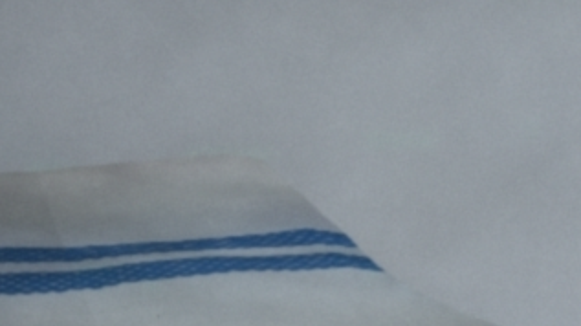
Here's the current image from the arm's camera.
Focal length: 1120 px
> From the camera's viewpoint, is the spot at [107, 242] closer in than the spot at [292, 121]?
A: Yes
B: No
A
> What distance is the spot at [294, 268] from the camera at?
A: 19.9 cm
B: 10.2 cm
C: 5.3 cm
A
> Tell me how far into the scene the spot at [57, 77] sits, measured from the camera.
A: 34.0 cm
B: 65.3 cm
A
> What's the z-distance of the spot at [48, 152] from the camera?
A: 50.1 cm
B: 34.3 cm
B
